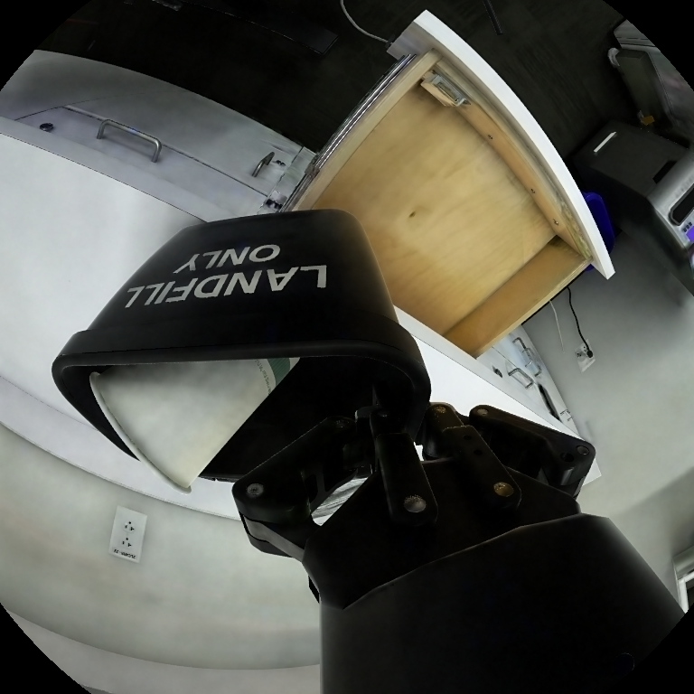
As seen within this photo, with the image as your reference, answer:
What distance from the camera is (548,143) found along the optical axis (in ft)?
0.66

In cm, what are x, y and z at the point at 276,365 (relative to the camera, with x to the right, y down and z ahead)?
(-3.9, 1.0, 16.4)

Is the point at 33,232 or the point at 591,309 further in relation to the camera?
the point at 591,309

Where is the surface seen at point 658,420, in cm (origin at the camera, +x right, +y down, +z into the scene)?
(110.0, 26.0, 60.9)

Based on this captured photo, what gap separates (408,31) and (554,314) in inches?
54.42

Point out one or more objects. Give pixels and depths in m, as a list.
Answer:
- cabinet (141,80): 0.435 m

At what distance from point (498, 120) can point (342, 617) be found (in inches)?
14.14

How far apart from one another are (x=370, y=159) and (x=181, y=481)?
14.84 inches

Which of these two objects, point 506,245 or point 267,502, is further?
point 506,245

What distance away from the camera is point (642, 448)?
63.1cm

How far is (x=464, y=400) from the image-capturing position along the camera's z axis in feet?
1.39

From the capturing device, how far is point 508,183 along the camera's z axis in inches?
13.12

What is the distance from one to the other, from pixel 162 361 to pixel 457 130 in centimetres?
39.6

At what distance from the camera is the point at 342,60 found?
2.049 ft

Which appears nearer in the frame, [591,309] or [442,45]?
[442,45]

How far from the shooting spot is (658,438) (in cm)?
58.6

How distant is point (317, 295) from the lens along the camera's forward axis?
0.12 metres

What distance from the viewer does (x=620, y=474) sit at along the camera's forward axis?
0.67 m
